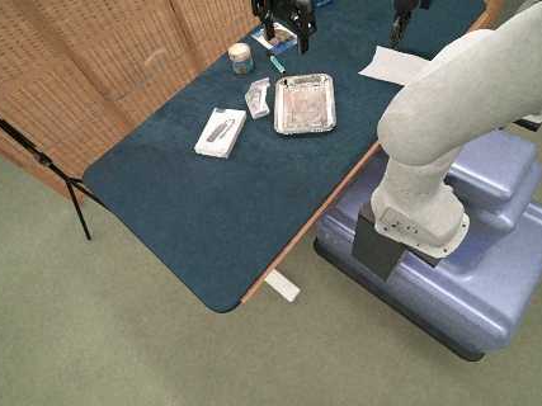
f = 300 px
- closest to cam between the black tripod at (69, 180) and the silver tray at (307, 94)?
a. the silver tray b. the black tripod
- a
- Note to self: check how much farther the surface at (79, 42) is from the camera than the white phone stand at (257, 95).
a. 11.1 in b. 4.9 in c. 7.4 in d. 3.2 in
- a
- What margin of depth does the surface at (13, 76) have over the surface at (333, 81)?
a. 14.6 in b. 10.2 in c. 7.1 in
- b
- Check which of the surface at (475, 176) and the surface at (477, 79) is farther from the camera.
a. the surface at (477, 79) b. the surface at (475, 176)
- b
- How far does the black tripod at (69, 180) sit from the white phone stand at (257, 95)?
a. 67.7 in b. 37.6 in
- b
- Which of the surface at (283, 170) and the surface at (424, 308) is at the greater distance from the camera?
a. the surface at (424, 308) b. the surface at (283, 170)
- a
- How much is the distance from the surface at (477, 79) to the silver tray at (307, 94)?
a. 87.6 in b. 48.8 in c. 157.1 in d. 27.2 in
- d
